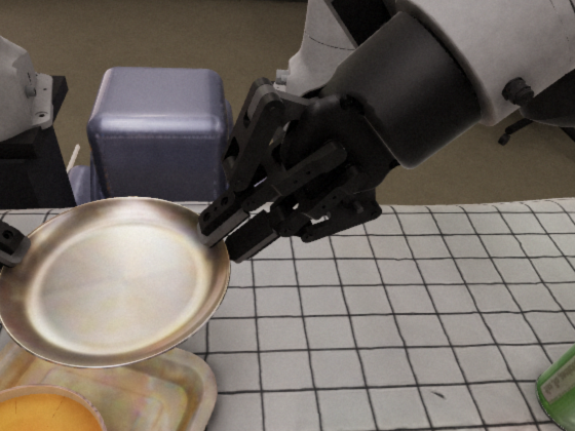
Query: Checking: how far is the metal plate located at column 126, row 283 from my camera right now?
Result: ~273 mm
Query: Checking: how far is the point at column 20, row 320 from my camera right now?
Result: ~239 mm
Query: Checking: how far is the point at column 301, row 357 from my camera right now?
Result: ~397 mm
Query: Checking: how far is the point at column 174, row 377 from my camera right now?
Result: ~361 mm
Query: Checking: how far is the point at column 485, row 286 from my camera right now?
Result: ~492 mm
